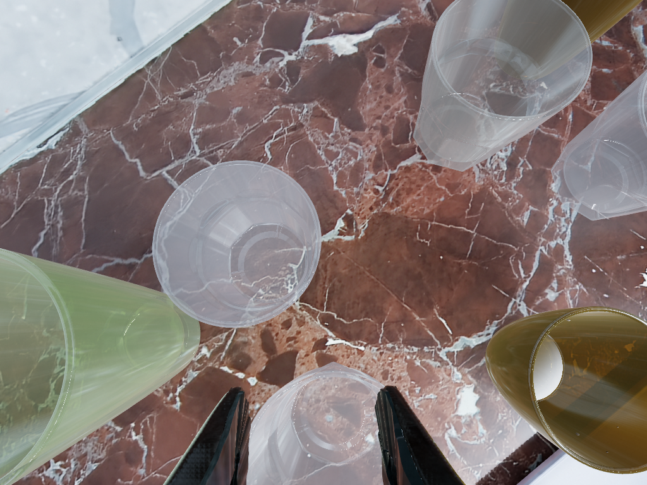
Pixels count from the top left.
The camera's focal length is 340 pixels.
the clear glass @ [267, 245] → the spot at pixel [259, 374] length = 9.2 cm
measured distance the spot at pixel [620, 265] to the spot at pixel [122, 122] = 39.9 cm
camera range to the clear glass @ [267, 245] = 25.0 cm
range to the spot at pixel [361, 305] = 24.8 cm
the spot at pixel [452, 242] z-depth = 25.4 cm
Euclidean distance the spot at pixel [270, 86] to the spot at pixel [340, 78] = 5.8 cm
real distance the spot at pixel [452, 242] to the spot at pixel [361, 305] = 8.3 cm
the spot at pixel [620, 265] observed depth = 24.7 cm
